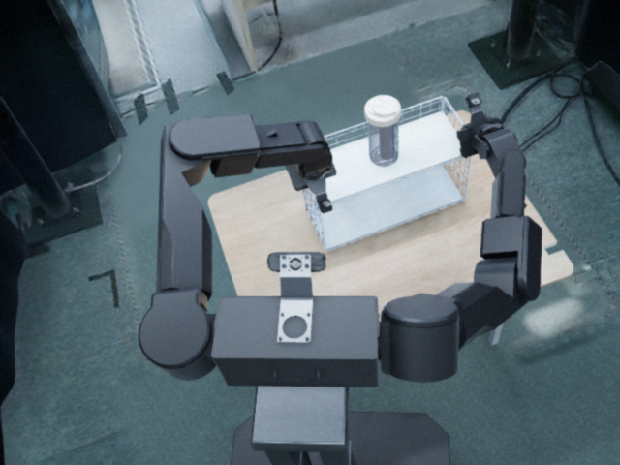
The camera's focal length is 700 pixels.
Straight-line distance, the lidded bottle located at (387, 117) to the spot at (331, 418): 71 centimeters.
In camera coordinates, the lidded bottle located at (387, 117) has a depth of 156 centimeters.
Straight-line distance, the spot at (433, 440) to the spot at (387, 323): 96 centimeters.
From the viewpoint of this photo, the spot at (331, 418) is 115 centimeters away.
Between the spot at (490, 281) and the spot at (275, 393), the distance is 50 centimeters.
Measured from the camera, the spot at (433, 440) is 194 centimeters away.
The distance from the camera to the spot at (275, 393) is 118 centimeters.
Comparing how far the spot at (490, 281) and the spot at (392, 244) are from the camera, the farther is the spot at (392, 244).
